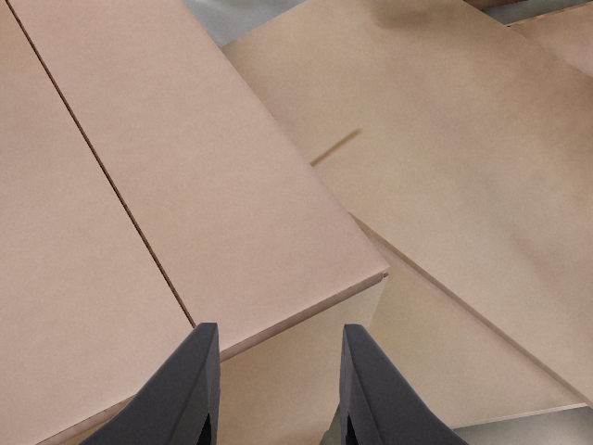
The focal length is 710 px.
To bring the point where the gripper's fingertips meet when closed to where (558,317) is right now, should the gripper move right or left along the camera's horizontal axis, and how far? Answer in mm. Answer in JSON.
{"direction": "right", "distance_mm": 157}

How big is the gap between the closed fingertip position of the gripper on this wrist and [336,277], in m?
0.104

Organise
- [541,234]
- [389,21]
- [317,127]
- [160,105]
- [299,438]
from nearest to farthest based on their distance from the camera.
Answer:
[160,105] < [299,438] < [541,234] < [317,127] < [389,21]

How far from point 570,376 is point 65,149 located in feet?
0.974

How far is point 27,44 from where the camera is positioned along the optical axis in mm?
275

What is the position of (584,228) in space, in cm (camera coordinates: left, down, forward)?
(-18.7, 0.4, 46.3)

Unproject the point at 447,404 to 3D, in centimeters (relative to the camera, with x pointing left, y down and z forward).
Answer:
(-8.1, 9.8, 38.2)

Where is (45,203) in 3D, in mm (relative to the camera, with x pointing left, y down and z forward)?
(81, -6, 231)

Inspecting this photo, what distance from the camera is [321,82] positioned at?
52.1 cm

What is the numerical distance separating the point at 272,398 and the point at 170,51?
0.454 feet

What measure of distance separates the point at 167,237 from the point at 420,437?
15.9 cm

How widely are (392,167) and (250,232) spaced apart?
26.2cm

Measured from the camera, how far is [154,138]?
251mm

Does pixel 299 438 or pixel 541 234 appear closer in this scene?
pixel 299 438

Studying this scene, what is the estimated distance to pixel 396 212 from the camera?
45.3 centimetres

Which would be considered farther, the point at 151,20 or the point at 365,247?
the point at 151,20

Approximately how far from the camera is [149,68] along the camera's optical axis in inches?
10.73

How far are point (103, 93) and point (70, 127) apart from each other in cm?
2.0

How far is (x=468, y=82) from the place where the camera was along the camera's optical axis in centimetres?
54.1

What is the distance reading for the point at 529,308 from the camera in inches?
16.52

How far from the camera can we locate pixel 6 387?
19.4 cm

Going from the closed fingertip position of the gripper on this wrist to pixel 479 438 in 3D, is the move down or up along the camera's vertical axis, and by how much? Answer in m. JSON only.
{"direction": "down", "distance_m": 0.101}

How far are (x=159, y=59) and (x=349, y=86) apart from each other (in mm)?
266

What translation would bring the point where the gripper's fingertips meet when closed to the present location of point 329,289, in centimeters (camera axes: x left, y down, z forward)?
(-1.3, -0.1, 10.0)

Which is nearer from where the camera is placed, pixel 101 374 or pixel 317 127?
pixel 101 374

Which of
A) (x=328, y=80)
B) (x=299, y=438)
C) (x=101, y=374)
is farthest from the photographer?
(x=328, y=80)

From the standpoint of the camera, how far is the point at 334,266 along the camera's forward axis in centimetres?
22.5
